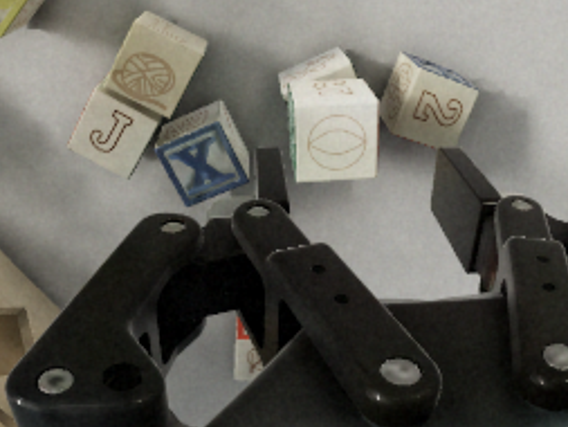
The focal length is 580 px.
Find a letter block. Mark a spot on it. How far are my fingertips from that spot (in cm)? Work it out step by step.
Where the fingertips would meet: at (356, 176), depth ≈ 17.1 cm
Letter block: at (120, 140), depth ≈ 23.5 cm
Ahead = object depth - fingertip depth = 23.5 - 17.1 = 6.4 cm
Right of the fingertips ≈ -8.3 cm
Down from the fingertips ≈ -1.3 cm
Total distance = √(ahead² + right² + down²) = √(6.4² + (-8.3)² + (-1.3)²) = 10.6 cm
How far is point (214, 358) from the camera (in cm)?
31.9
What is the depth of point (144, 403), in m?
0.074
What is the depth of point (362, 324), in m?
0.082
